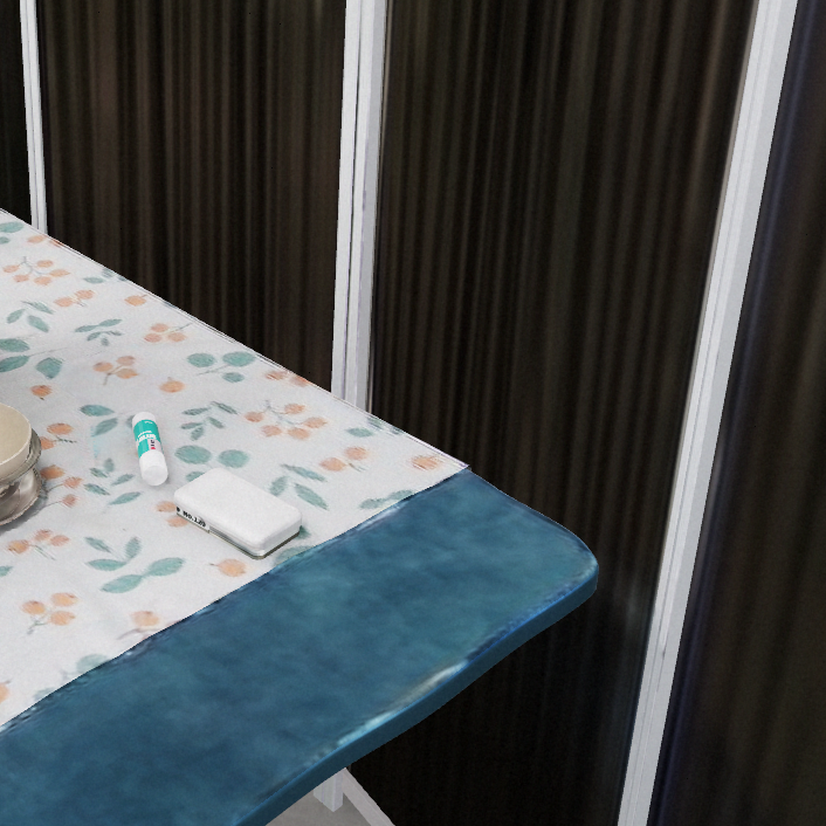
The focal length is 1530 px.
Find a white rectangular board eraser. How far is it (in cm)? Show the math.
Position in the image: (241, 520)
Edges: (187, 483), (288, 541)
Apparent size = √((288 − 187)² + (541 − 483)²) = 116 px
True size ≈ 10.8 cm
Distance from the camera = focal length × true size ÷ apparent size = 1530 × 10.8 ÷ 116 = 142.4 cm
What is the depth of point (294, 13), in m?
1.609
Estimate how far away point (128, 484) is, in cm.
142.0
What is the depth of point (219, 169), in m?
1.750
